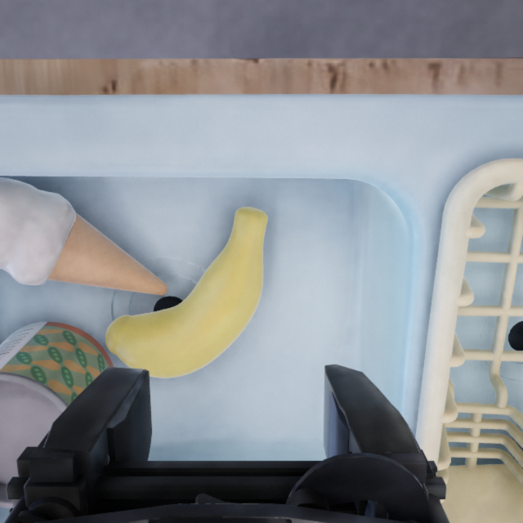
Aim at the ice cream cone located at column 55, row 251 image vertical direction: up
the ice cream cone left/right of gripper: left
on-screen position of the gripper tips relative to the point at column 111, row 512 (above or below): above
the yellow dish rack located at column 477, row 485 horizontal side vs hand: right
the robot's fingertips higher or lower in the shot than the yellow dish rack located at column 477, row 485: higher
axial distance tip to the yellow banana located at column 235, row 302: 7.8 centimetres
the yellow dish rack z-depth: 26.5 centimetres
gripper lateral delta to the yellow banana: 0.4 centimetres left
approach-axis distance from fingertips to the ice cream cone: 6.7 centimetres
